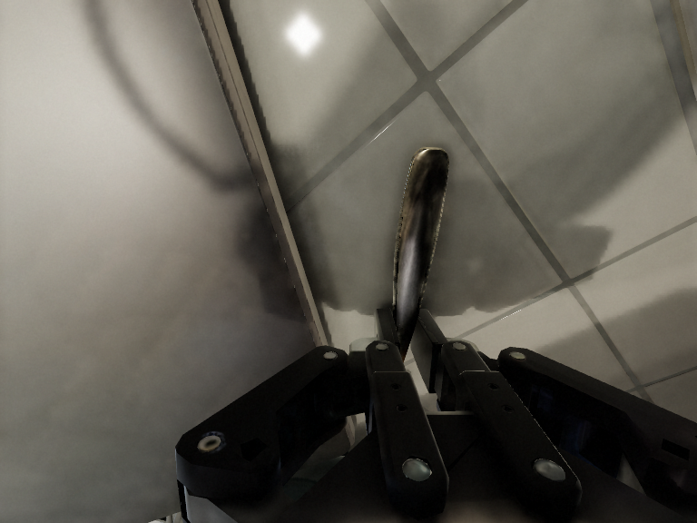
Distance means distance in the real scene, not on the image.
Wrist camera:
For the log: distance between the spot at (605, 58) and the spot at (404, 431)? Tell me briefly.
Answer: It comes to 11.8 cm.
camera to the spot at (96, 280) distance pls
Tell me briefly.
Answer: It's roughly 11.4 cm from the lens.
If you measured from the camera, how much farther would the spot at (22, 292) be than the spot at (404, 431)? Tell me briefly.
Answer: The spot at (22, 292) is farther by 3.3 cm.
Check if the spot at (201, 245) is closer to camera than the spot at (632, 419). Return a boolean.
Answer: False
How far into the scene is the spot at (355, 229), counting from the camera? Tell me briefly.
Answer: The spot at (355, 229) sits about 13.9 cm away.
